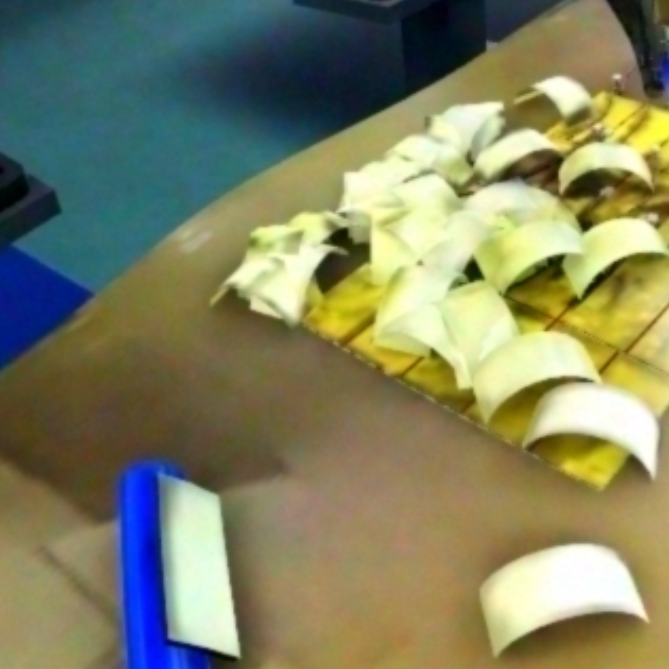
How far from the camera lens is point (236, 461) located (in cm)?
23.8

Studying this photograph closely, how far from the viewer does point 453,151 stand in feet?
1.064

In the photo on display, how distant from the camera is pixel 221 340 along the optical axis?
277 millimetres

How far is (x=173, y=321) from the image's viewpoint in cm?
28.8

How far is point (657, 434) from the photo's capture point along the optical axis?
21.4cm

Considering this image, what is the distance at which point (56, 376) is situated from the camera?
0.902 ft

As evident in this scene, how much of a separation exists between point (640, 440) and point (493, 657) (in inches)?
2.70

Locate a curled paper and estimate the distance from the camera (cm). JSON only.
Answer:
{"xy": [512, 614], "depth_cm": 17.9}

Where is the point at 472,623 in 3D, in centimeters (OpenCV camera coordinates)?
(3.0, 6.8, 19.0)

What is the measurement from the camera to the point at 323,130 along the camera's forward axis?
1.991 m

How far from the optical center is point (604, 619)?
183 millimetres

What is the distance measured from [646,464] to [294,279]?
0.128 m

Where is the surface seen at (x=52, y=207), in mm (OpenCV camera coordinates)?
(-127, -53, 360)
